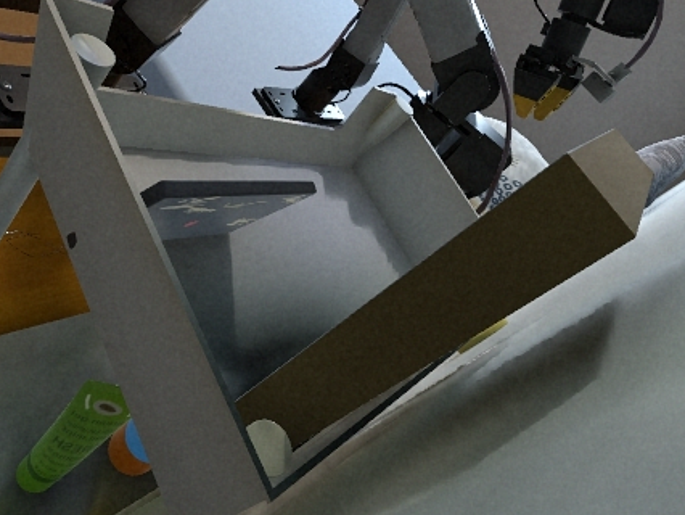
the green cream tube seen at (87,419) depth value = 0.352 m
the spot at pixel (573,190) depth (from camera) = 0.146 m
the green cream tube seen at (87,419) to the spot at pixel (590,211) dist = 0.322 m
the spot at pixel (475,304) distance from lens = 0.166 m
viewer distance to the spot at pixel (280,108) = 0.981 m
depth to the spot at pixel (590,211) = 0.145 m
